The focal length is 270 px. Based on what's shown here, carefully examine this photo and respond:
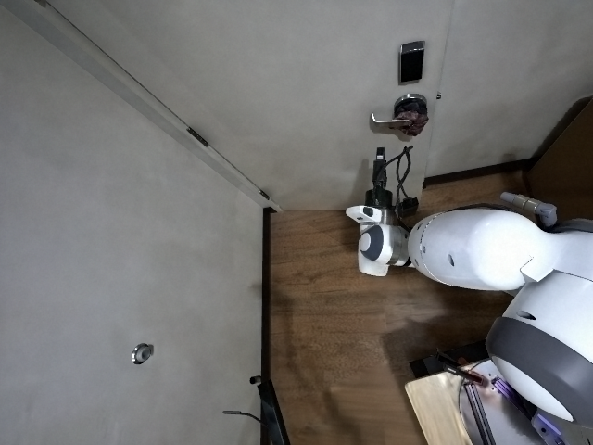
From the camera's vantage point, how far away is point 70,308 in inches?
27.72

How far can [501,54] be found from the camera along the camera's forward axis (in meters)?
0.83

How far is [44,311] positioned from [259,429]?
1.28 metres

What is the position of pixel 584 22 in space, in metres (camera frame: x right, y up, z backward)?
(0.816, 0.566, -0.752)

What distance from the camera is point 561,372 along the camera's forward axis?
8.64 inches

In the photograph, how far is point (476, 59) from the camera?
2.789ft

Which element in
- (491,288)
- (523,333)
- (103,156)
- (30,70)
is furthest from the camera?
(103,156)

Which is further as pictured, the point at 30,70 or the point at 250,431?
the point at 250,431

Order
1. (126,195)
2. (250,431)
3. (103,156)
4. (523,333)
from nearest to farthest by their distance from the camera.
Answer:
1. (523,333)
2. (103,156)
3. (126,195)
4. (250,431)

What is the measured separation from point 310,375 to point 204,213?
110.5 cm

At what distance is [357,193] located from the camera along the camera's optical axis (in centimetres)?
147.8

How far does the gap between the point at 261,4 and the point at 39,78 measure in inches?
25.14

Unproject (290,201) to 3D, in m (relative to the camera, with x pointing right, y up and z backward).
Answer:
(-0.040, 0.139, -1.764)

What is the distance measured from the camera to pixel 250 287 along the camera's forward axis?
1.58 meters

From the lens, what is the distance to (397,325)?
4.827 ft

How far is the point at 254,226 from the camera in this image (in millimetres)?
1745

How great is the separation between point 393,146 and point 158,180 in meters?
0.92

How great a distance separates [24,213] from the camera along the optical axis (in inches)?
25.32

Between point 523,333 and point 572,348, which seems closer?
point 572,348

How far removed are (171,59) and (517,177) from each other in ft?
5.81

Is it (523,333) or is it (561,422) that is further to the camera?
(561,422)

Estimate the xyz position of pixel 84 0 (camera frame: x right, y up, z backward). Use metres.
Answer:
(-0.504, 0.529, -0.632)

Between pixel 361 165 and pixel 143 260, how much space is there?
0.95 metres
